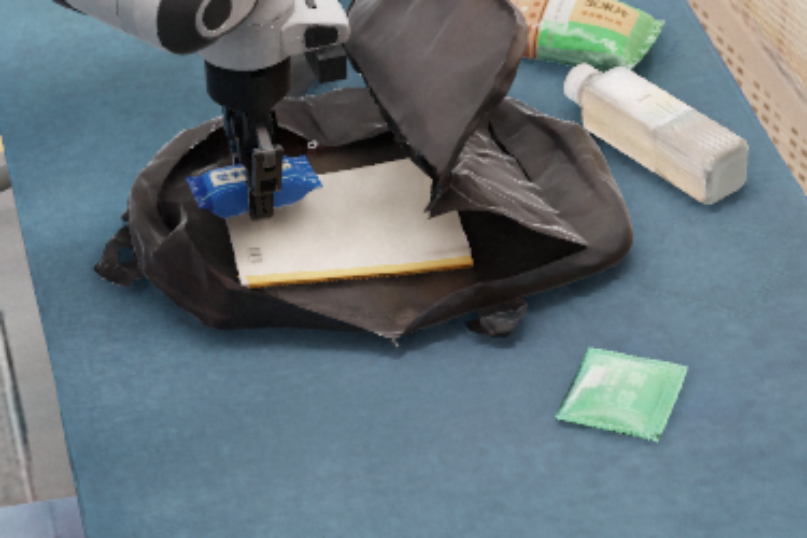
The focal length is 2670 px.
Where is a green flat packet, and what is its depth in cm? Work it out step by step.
Location: (620, 386)
Edge pixels: (572, 381), (673, 404)
Apparent size = √((673 - 572)² + (404 - 381)²) = 104 px
Actual size ≈ 8.6 cm
Depth = focal length · actual size / apparent size = 2670 · 8.6 / 104 = 220.8 cm
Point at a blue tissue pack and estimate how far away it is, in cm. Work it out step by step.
Location: (229, 199)
Edge pixels: (214, 170), (226, 216)
Apparent size = √((226 - 214)² + (216 - 170)²) = 48 px
Actual size ≈ 4.5 cm
Depth = focal length · actual size / apparent size = 2670 · 4.5 / 48 = 250.3 cm
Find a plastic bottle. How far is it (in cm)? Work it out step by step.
Location: (670, 121)
Edge pixels: (581, 82), (744, 184)
Apparent size = √((744 - 581)² + (184 - 82)²) = 192 px
Actual size ≈ 18.2 cm
Depth = focal length · actual size / apparent size = 2670 · 18.2 / 192 = 253.1 cm
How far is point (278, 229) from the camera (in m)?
2.405
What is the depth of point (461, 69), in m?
2.248
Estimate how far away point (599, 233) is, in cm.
234.4
